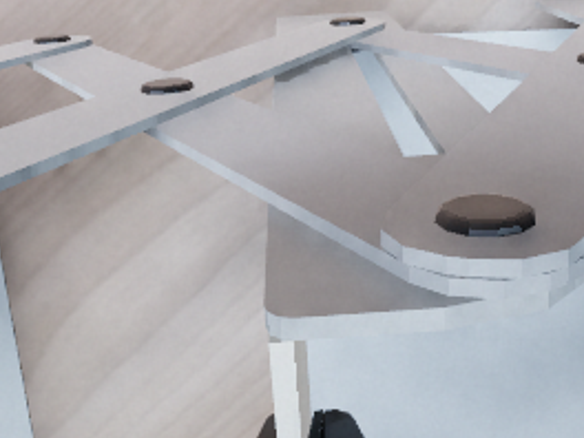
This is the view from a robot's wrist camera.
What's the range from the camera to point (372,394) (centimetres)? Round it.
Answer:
23 centimetres or so.
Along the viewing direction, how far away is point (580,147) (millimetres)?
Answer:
Around 71 millimetres.
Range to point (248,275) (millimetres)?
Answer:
About 219 millimetres.
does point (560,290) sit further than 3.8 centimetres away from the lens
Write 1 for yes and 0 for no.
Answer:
1
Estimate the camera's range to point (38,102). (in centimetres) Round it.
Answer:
Roughly 20 centimetres from the viewpoint.
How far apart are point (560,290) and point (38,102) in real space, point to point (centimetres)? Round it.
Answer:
Close to 17 centimetres.
